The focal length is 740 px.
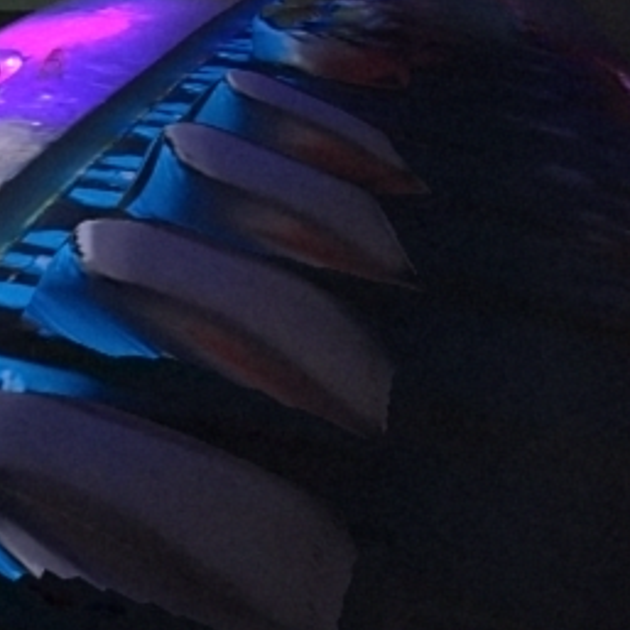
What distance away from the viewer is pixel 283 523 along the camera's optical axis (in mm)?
290

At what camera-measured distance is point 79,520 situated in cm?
24.8

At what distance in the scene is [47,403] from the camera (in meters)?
0.283

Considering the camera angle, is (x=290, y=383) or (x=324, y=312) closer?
(x=290, y=383)

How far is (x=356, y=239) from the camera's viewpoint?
1.615 feet

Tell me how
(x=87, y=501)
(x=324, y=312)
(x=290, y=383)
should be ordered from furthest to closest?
(x=324, y=312) → (x=290, y=383) → (x=87, y=501)

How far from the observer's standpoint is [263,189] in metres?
0.486

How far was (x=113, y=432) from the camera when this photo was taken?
28.4cm

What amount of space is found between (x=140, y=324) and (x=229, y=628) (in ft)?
0.539

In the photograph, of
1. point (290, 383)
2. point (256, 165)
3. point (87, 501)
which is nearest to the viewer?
point (87, 501)

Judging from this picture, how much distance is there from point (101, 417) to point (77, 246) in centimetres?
11.6

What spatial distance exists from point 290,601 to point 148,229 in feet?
0.704

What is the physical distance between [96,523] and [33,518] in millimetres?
25

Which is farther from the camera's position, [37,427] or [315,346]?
[315,346]

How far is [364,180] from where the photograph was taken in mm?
599

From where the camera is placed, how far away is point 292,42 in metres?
0.839

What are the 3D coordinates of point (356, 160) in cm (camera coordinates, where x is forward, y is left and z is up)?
(60.1, -3.5, 12.8)

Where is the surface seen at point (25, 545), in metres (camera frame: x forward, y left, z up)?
(0.257, 0.111, -0.087)

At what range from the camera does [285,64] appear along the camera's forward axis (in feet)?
2.795

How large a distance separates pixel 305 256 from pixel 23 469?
0.279m

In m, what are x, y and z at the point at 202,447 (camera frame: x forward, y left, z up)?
(0.303, 0.047, -0.055)

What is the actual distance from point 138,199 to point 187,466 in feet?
0.909
